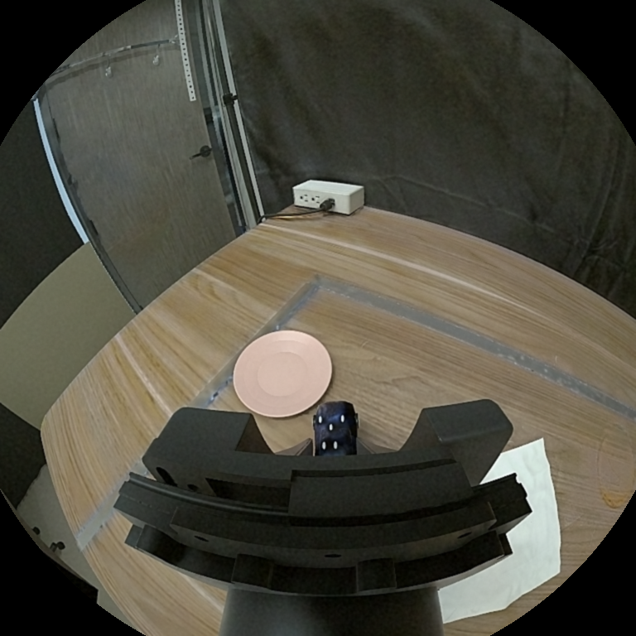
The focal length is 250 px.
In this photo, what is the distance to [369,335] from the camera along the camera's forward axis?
0.262m

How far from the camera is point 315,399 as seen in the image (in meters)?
0.208

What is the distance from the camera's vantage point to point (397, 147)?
36.7 cm

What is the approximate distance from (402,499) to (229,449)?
0.101 feet

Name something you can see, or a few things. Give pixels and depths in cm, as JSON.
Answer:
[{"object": "white box", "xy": [323, 199], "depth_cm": 46.8}, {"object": "pink disc", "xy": [296, 375], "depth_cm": 23.4}]

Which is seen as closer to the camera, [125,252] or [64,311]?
[64,311]

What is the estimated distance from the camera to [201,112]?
1104mm

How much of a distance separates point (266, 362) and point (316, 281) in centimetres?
13.7

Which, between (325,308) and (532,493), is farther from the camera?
(325,308)

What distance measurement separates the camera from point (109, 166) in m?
0.827

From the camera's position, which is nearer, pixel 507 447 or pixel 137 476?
pixel 137 476

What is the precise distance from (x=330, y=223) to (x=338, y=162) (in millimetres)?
156

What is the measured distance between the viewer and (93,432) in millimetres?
190

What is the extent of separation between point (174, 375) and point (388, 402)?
22.9 centimetres

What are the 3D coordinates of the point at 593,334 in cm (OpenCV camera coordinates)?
(42.7, 2.5, 21.4)

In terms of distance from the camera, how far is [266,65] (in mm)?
326

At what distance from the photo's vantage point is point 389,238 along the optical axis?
1.298 feet

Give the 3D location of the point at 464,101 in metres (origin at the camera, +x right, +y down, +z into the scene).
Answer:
(0.230, -0.338, 0.234)
